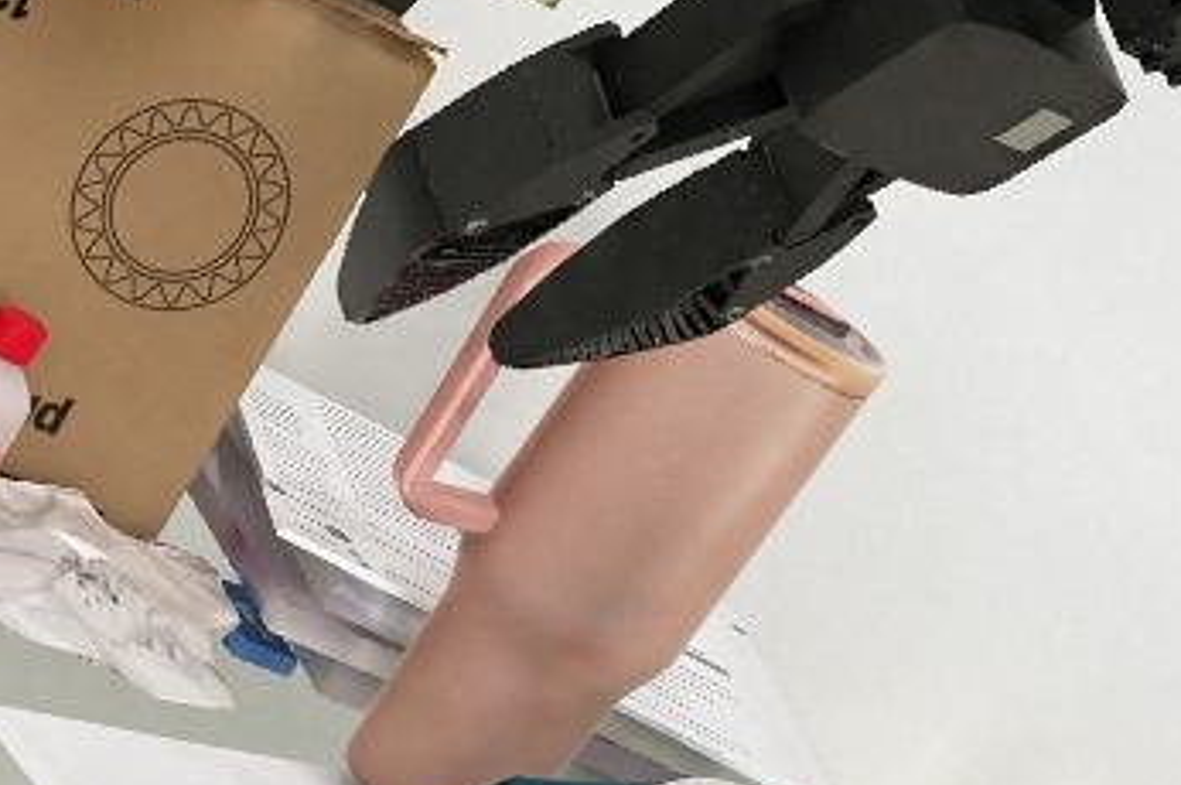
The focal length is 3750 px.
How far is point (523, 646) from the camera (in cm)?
148.0
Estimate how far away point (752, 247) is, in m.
0.86
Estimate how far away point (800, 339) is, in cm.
143.4
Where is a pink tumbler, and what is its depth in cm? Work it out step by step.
Pixel: (725, 418)
Edge pixels: (392, 463), (687, 644)
Size in the image = √((687 − 392)² + (644 − 463)²) = 346 px
Physical size ≈ 13.8 cm
Distance = focal length × physical size / size in the image = 3750 × 13.8 / 346 = 149.6 cm
